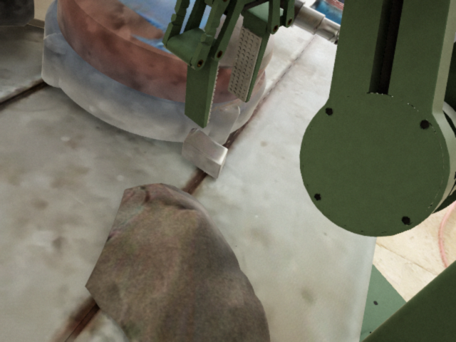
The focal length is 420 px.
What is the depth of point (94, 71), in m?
0.394
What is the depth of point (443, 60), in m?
0.172
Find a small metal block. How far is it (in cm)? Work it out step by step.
Pixel: (206, 154)
Endpoints: (185, 138), (223, 165)
Size in the image = sqrt((223 - 185)^2 + (165 - 138)^2) = 47 px
Real size: about 4.6 cm
Depth = focal length * real size / size in the image = 420 * 4.6 / 47 = 41.1 cm
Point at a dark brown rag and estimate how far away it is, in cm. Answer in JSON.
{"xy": [178, 263], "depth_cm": 31.2}
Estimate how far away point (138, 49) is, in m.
0.370
